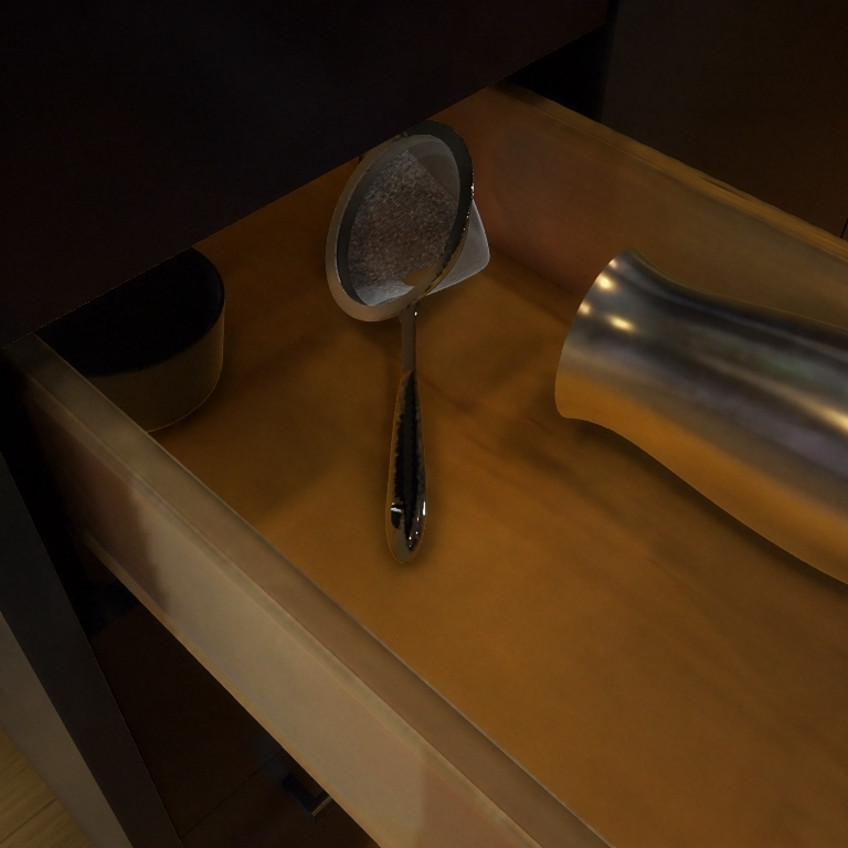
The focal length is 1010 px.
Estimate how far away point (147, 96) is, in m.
0.30
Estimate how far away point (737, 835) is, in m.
0.33
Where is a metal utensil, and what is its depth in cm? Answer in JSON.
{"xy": [389, 229], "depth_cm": 52.3}
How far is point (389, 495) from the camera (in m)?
0.41
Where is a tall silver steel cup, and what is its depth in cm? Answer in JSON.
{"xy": [697, 401], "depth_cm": 37.2}
